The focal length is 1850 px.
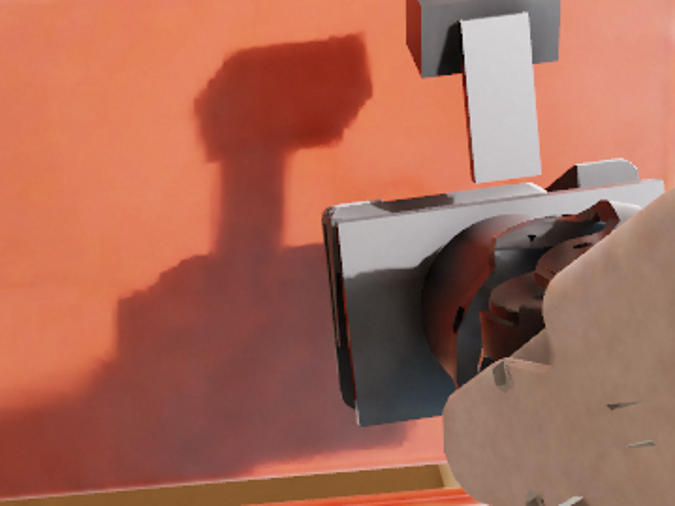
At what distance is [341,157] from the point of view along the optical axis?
658 mm

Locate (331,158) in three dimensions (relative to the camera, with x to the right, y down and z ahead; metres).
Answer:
(-0.002, -0.033, 0.658)

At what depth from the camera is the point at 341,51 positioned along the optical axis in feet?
2.103

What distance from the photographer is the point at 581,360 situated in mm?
393

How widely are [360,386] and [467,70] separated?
104 millimetres

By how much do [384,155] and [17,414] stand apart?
168 millimetres

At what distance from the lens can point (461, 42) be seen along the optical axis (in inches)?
21.49

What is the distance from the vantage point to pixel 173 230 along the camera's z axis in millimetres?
661

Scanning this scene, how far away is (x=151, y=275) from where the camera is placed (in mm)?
668

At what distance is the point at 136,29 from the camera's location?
2.061 ft

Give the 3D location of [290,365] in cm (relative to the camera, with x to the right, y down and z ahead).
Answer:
(-1.8, 4.2, 69.1)

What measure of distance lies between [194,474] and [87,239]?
10.7 cm

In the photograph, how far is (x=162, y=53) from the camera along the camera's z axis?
633 mm

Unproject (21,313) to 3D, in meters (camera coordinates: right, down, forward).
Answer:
(-0.115, 0.022, 0.668)

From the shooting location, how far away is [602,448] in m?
0.392
